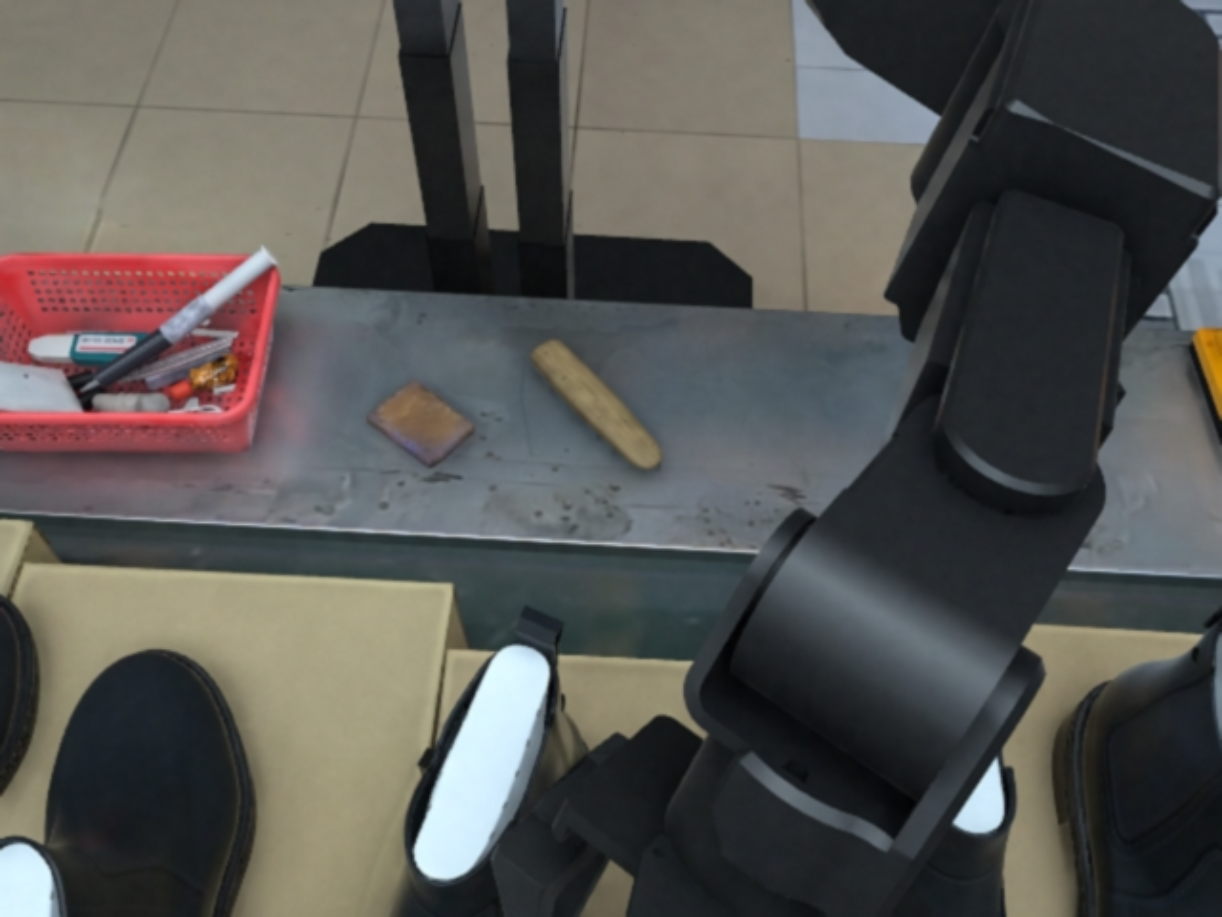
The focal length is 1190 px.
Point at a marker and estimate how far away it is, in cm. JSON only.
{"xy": [163, 341], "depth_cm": 86.5}
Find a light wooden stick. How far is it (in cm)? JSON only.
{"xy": [642, 451], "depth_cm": 85.9}
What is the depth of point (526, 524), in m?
0.840
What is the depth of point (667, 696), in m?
0.655
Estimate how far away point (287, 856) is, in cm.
60.4
